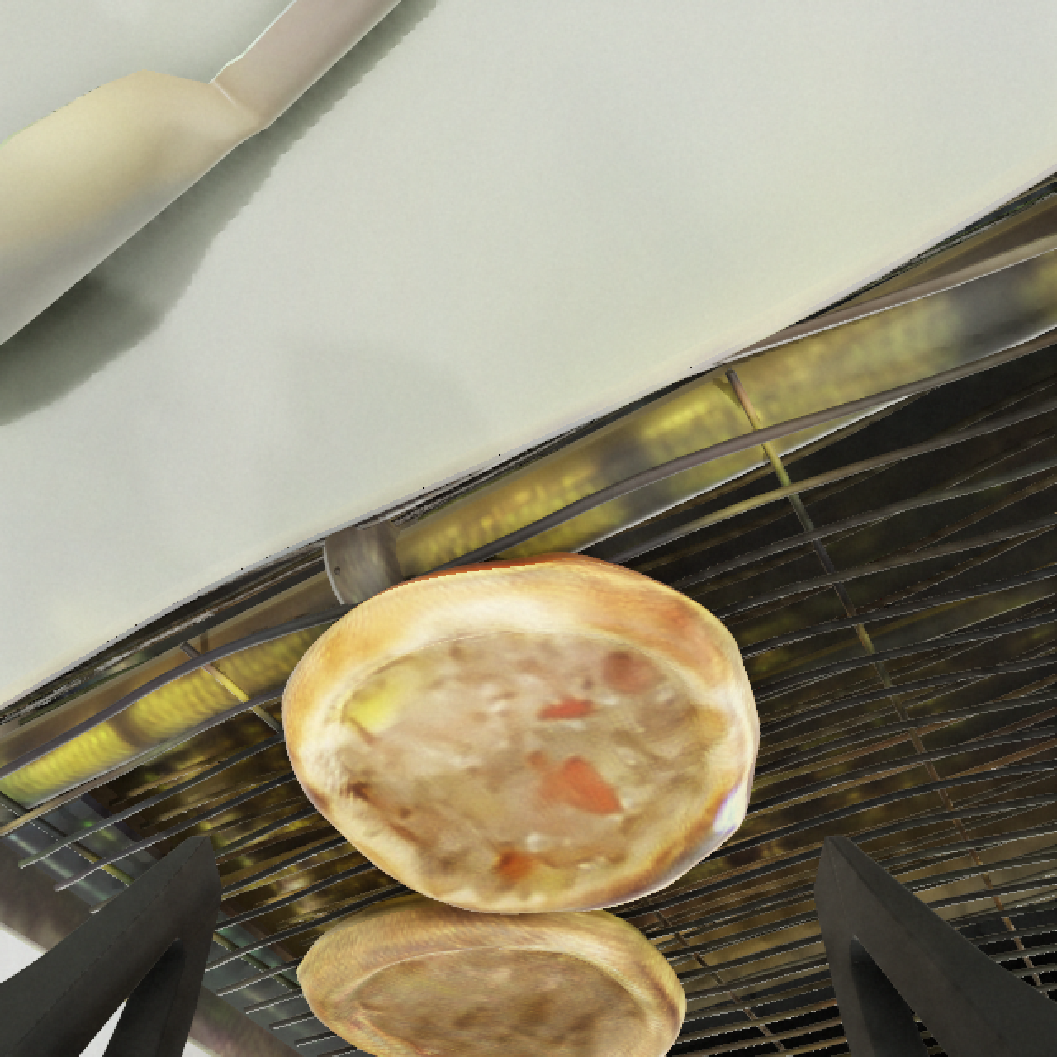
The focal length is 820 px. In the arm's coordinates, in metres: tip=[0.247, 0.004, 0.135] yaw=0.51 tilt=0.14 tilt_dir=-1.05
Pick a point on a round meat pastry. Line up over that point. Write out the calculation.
Round meat pastry: at (567, 755)
Going straight down, the gripper lands at: (519, 686)
Offset right in the picture ≈ 0.011 m
Offset up in the picture ≈ -0.022 m
Picture right, in the arm's axes = (cos(yaw), sin(yaw)) = (cos(0.51), sin(0.51)) = (0.873, 0.488)
Picture up, in the arm's axes = (-sin(yaw), cos(yaw)) = (-0.488, 0.873)
Move = offset right · picture right + offset up · picture up = 0.011 · (0.873, 0.488) + (-0.022) · (-0.488, 0.873) = (0.020, -0.014) m
Goal = tip + move = (0.247, 0.004) + (0.020, -0.014) = (0.267, -0.010) m
Length of the move = √(0.020² + (-0.014)²) = 0.024 m
Lined up before the move (within 0.02 m)? 0.024 ≥ 0.02, so no
